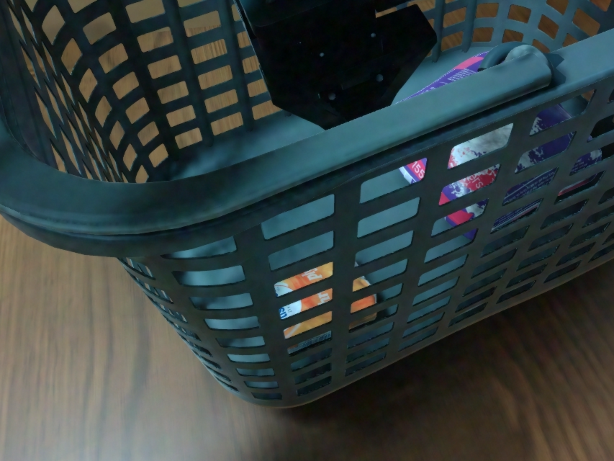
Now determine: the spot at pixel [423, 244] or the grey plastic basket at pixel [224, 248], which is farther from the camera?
The grey plastic basket at pixel [224, 248] sits farther back.
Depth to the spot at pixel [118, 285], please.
About 0.482 metres from the camera.
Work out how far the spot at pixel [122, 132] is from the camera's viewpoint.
That's 0.585 metres.
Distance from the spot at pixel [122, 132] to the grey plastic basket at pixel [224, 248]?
0.197 metres or so.
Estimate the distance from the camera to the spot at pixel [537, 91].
It's 0.189 metres away.
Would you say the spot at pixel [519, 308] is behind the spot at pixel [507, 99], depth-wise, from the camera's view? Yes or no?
Yes.
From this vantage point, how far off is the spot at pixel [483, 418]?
Somewhere near 0.404 metres.
